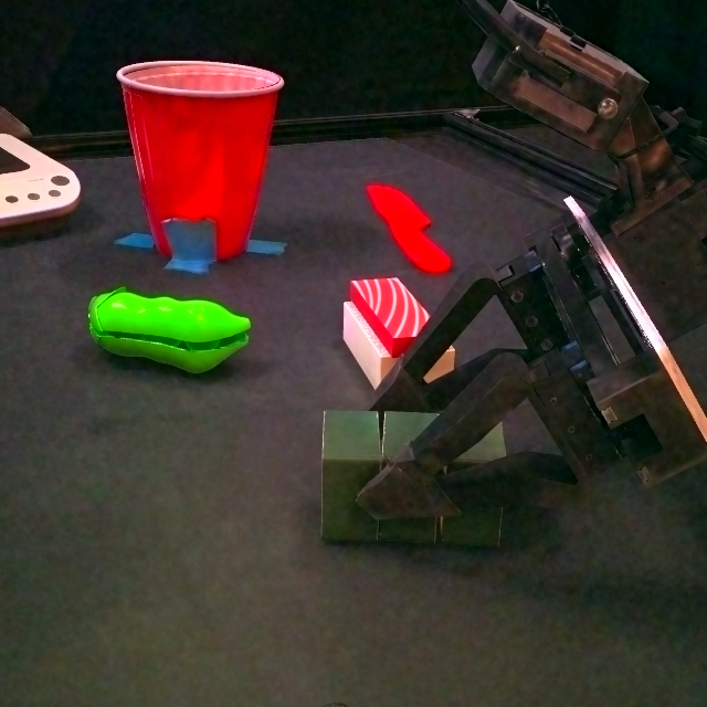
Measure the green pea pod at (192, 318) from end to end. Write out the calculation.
Real size ≈ 8.2 cm
Edges: (88, 306), (250, 326)
Size in pixels = √((250 - 88)² + (326 - 306)²) = 163 px
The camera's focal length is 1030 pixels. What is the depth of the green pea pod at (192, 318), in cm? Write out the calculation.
Distance from the camera = focal length · real size / size in pixels = 1030 · 8.2 / 163 = 51.8 cm
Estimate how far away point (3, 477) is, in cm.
41.7
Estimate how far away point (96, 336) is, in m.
0.505
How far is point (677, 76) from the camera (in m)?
0.986
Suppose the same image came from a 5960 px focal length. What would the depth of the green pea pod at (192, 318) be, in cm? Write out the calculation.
Distance from the camera = focal length · real size / size in pixels = 5960 · 8.2 / 163 = 299.8 cm
